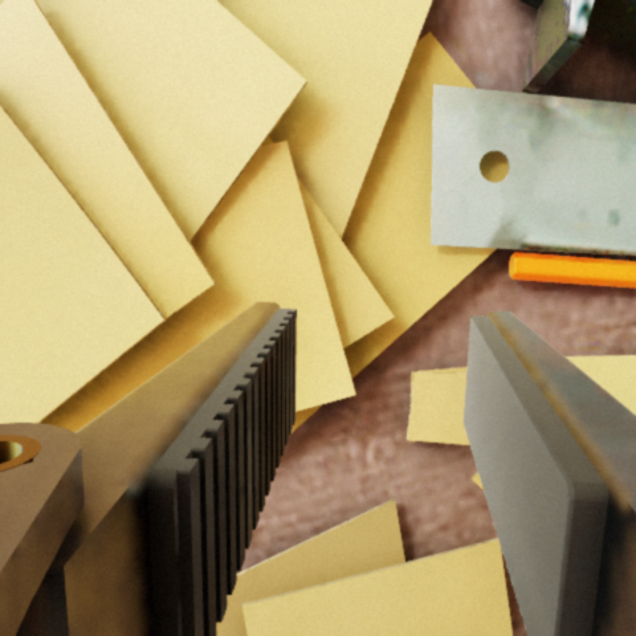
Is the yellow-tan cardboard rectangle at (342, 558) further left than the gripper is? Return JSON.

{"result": true}

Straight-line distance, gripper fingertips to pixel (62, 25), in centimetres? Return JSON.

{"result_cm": 11.2}

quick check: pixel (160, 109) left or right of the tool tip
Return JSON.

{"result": "left"}

